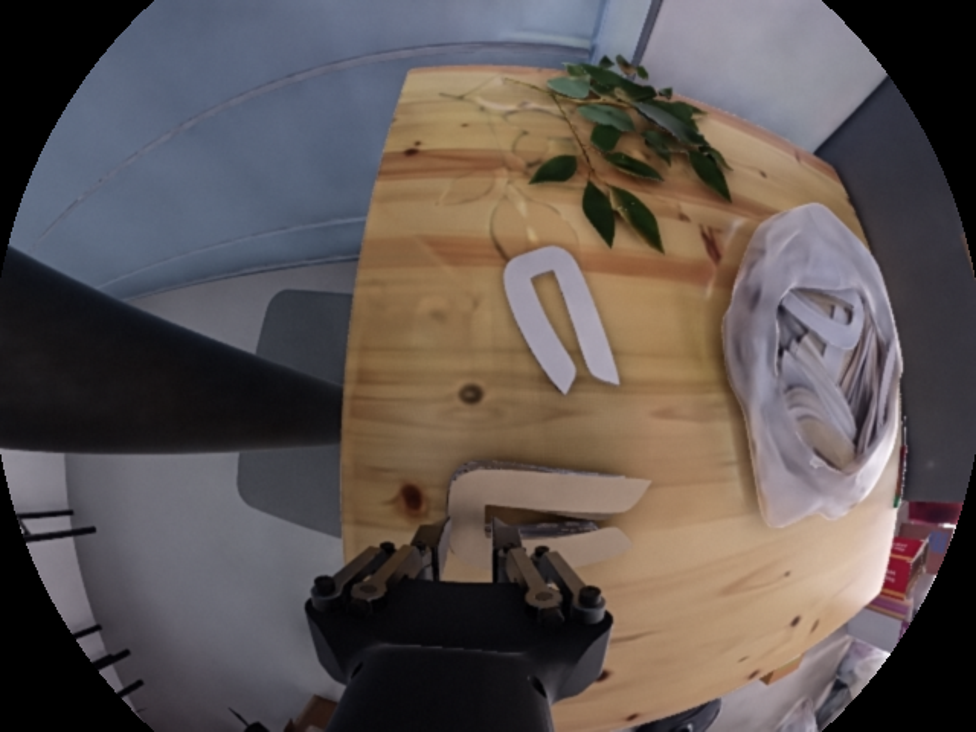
Q1. Left or right: which way must the jaws travel to line up with the green leafy branch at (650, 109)?
A1. Right.

Q2. how far ahead of the gripper tips is the green leafy branch along its axis
(Unit: cm)
A2. 5.8 cm.

